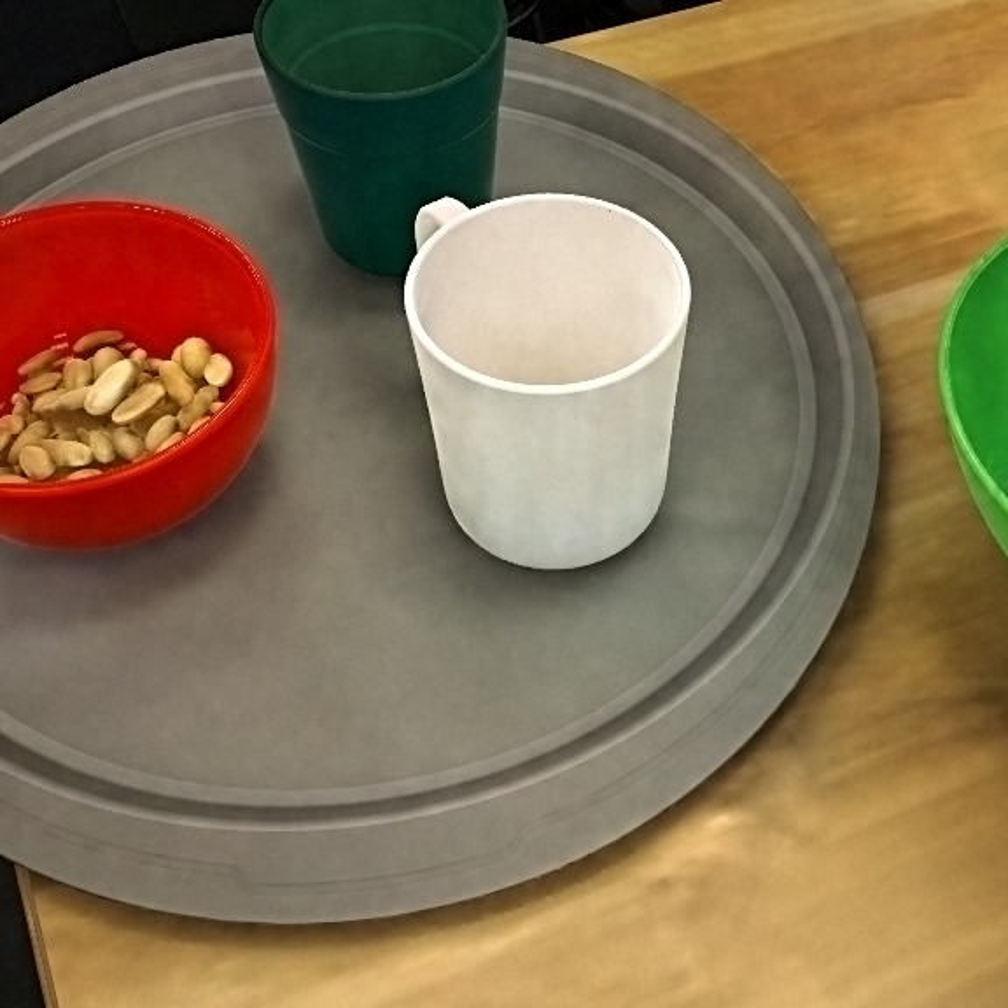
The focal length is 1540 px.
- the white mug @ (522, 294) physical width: 65 millimeters
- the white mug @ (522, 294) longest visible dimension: 102 millimeters
